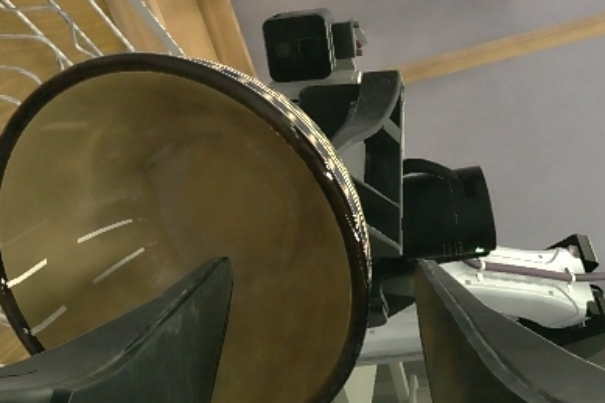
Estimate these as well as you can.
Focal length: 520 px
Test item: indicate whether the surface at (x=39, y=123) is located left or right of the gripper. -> left
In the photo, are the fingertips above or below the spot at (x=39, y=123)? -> below
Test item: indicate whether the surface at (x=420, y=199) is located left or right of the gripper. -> right
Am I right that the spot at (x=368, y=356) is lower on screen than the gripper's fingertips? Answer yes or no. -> yes
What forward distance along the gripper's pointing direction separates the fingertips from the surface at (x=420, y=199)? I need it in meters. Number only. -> 0.136
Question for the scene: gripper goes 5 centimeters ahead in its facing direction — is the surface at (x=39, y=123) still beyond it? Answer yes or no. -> no
